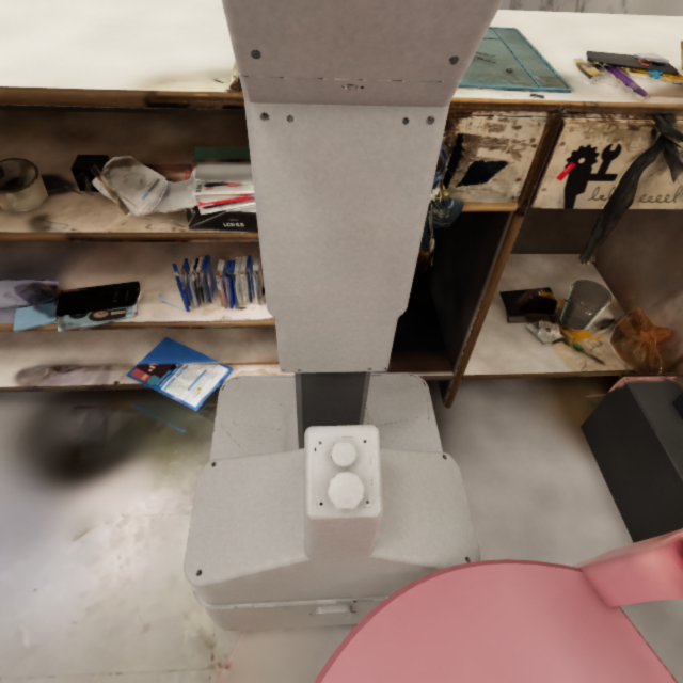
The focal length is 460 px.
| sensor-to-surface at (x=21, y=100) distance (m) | 0.683 |
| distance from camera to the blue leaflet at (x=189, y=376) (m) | 1.235 |
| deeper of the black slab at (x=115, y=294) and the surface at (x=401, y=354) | surface at (x=401, y=354) |
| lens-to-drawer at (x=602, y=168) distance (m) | 0.802 |
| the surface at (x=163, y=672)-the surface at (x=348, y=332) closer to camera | surface at (x=348, y=332) |
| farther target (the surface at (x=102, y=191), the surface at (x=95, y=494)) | surface at (x=95, y=494) |
